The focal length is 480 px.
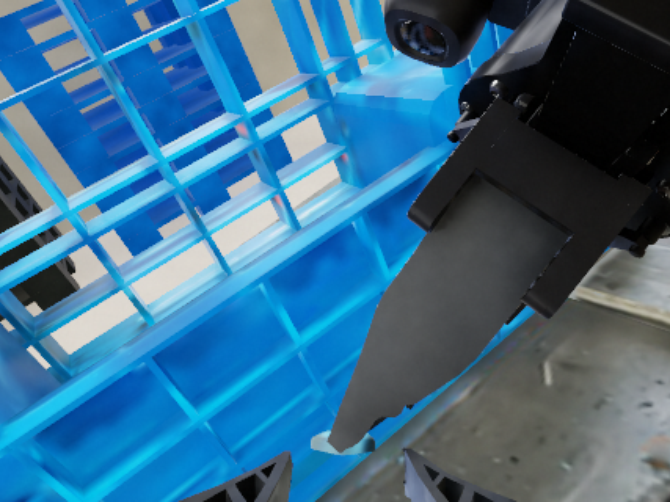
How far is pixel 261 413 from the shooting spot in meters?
0.292

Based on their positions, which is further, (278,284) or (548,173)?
(278,284)

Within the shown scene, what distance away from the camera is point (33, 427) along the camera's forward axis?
0.209 m

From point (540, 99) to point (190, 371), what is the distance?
217 mm

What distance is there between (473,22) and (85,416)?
24.0 centimetres

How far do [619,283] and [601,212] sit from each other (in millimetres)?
337

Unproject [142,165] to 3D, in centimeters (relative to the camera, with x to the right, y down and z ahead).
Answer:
(-13.1, -5.8, 32.6)

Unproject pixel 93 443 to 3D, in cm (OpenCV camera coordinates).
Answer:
(-12.2, 9.7, 24.2)

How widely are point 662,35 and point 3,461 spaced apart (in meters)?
0.279

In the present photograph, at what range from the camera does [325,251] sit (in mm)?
280

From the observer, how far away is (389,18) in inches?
5.67

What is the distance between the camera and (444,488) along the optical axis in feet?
0.311

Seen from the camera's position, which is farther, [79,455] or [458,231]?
[79,455]

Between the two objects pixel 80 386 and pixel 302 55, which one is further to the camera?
pixel 302 55

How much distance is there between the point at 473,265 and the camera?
0.106 m

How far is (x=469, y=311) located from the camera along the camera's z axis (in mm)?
106

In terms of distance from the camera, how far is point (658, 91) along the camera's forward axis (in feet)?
0.243

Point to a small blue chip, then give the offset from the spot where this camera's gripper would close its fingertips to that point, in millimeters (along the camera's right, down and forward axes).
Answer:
[366, 443], offset (5, -4, 13)
